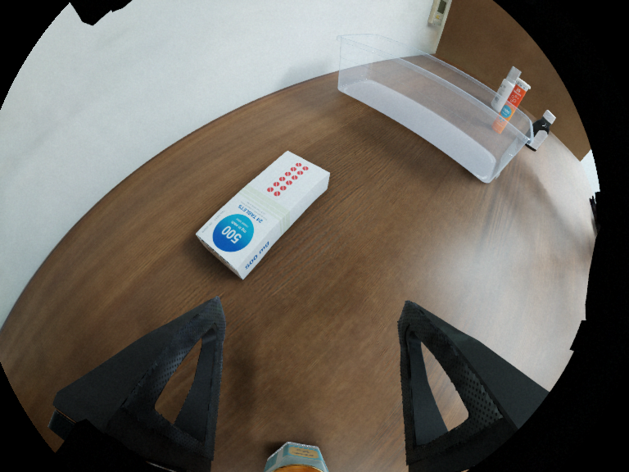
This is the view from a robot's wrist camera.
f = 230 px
Question: In the wrist camera's image, what's the vertical gap between the clear plastic container at (x=459, y=118) and the gripper's pointing direction?
1: down: 4.2 inches 2: up: 4.2 inches
Answer: 2

Question: Work out how much the end effector should move sideways and vertically to point at the white medicine box at (x=269, y=220).
1: right: 1.4 inches and up: 0.3 inches 2: left: 1.4 inches and up: 0.3 inches
Answer: 2

Question: Do I correct left or right to get aligned with the clear plastic container at (x=459, y=118)?
1: right 2: left
Answer: 1

Question: to get to the surface at (x=59, y=170), which way does the gripper go and how far on each axis
1: right: 11.1 inches, down: 3.1 inches and forward: 3.1 inches 2: left: 11.1 inches, up: 3.1 inches and forward: 3.1 inches 3: right: 11.1 inches, up: 3.1 inches and forward: 3.1 inches 4: left: 11.1 inches, down: 3.1 inches and forward: 3.1 inches
Answer: 2

Question: what's the forward distance to the white medicine box at (x=269, y=220) from the fingertips along the gripper's pointing direction
1: 1.8 inches 2: 3.6 inches
Answer: 2

Question: how far ahead along the gripper direction is the clear plastic container at (x=459, y=118)
1: 8.0 inches 2: 14.8 inches 3: 2.3 inches 4: 4.3 inches
Answer: 1

Question: Tell me the sideways offset of the surface at (x=393, y=251) relative to the end effector.
1: left: 2.8 inches 2: right: 2.8 inches
Answer: 2

Question: Along the direction of approach, how far does the surface at (x=365, y=227) lie ahead of the tips?
1: 4.8 inches 2: 2.8 inches 3: 8.1 inches 4: 1.6 inches
Answer: 1

